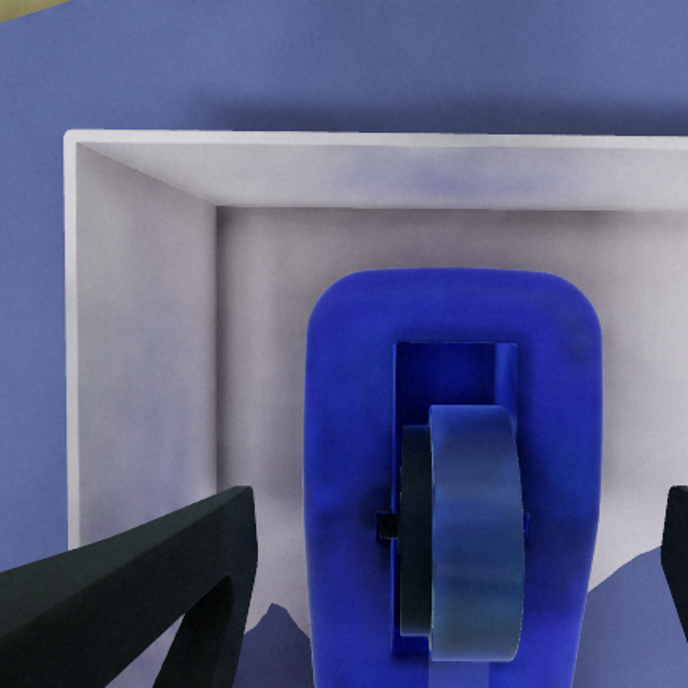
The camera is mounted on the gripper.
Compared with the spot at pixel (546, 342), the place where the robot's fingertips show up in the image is lower.
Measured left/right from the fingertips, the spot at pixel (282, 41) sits 0.039 m left.
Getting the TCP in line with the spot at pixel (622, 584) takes 0.044 m right and 0.048 m down.
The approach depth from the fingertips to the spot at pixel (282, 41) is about 0.078 m.
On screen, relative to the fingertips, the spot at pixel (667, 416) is higher.
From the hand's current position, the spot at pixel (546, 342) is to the right.
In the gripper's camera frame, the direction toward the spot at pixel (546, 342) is up.
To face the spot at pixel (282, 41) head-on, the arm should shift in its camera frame up.
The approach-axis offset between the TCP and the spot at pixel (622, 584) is 0.044 m.
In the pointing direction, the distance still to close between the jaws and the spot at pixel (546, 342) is 0.011 m.
